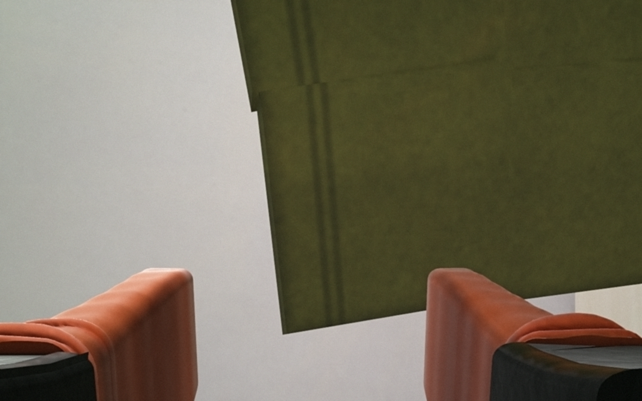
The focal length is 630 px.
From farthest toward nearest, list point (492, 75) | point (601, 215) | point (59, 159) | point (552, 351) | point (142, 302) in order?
point (59, 159), point (601, 215), point (492, 75), point (142, 302), point (552, 351)

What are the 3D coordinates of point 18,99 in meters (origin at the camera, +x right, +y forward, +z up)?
(-0.243, 0.503, 0.081)

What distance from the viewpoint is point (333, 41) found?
0.555 feet

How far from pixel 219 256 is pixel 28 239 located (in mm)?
146

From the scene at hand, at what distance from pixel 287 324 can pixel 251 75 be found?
0.252 feet

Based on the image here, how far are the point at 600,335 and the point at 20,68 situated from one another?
543 mm

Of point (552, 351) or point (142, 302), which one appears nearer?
point (552, 351)

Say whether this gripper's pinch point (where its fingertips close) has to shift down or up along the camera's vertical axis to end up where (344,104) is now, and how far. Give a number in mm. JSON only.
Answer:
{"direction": "up", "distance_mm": 50}

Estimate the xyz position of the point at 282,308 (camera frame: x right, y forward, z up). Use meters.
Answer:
(-0.012, 0.193, -0.033)

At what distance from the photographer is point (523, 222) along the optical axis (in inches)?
7.81

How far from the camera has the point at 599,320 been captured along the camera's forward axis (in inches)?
2.54

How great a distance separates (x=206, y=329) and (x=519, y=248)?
0.344 metres

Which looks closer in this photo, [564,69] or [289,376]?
[564,69]

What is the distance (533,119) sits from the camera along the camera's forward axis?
0.188 meters

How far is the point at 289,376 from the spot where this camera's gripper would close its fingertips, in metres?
0.420

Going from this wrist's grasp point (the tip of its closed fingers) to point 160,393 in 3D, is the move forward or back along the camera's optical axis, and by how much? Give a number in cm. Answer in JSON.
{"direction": "back", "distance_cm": 2.1}

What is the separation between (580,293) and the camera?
68.2 centimetres

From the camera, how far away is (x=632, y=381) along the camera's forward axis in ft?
0.126

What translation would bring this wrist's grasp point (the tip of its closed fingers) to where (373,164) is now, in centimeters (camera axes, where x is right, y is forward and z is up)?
(1.7, 7.4, 3.4)

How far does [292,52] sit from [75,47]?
438mm

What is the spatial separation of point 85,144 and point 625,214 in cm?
42.8

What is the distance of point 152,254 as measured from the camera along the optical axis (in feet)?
1.643

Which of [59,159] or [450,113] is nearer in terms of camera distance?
[450,113]

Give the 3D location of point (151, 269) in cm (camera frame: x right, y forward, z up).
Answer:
(-2.8, 10.2, -1.1)

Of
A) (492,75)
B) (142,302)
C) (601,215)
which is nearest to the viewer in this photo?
(142,302)

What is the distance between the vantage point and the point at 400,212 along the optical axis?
0.620ft

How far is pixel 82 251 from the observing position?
47.8 centimetres
